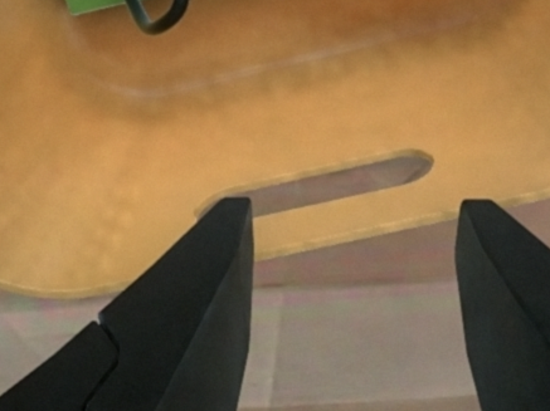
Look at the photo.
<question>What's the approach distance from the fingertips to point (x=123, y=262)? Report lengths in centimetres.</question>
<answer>2.5 centimetres</answer>
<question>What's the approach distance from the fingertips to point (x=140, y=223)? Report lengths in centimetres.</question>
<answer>3.8 centimetres</answer>
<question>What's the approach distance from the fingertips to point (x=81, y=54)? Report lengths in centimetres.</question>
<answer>9.8 centimetres</answer>
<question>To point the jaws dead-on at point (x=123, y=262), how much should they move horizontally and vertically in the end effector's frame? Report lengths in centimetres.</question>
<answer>left: 4.1 centimetres / down: 2.4 centimetres</answer>
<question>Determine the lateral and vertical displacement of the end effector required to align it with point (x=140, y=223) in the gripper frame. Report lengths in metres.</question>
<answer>left: 0.041 metres / down: 0.024 metres</answer>
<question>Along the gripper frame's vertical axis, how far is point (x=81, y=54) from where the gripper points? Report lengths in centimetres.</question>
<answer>down: 1.3 centimetres</answer>
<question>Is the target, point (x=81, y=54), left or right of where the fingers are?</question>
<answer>left</answer>
